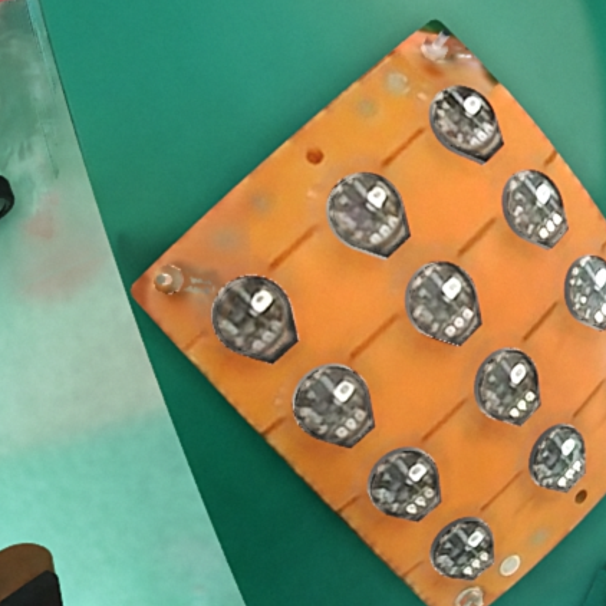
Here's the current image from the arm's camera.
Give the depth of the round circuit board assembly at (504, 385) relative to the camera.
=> 16.7 cm
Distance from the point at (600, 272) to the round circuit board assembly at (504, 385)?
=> 5.9 cm
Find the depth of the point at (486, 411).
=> 16.7 cm
